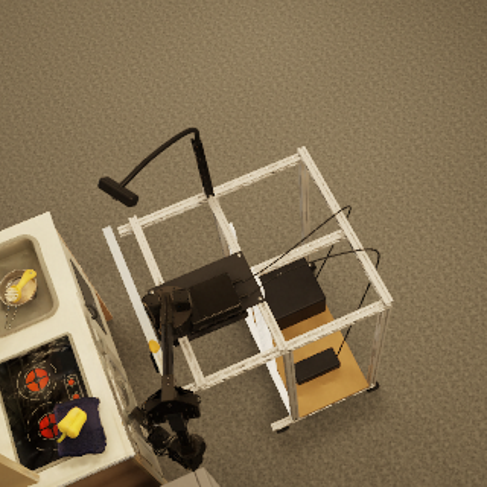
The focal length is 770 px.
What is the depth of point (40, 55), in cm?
307.0
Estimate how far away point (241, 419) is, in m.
2.324
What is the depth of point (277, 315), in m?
2.263
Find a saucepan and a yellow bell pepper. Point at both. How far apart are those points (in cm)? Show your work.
Saucepan: pixel (6, 282), depth ~ 190.5 cm
Yellow bell pepper: pixel (73, 426), depth ~ 159.7 cm
Gap across the image ~ 36.9 cm
Depth gap = 190.5 - 159.7 = 30.8 cm
Distance = sqrt(gap across the image**2 + depth gap**2) = sqrt(36.9**2 + 30.8**2) = 48.1 cm
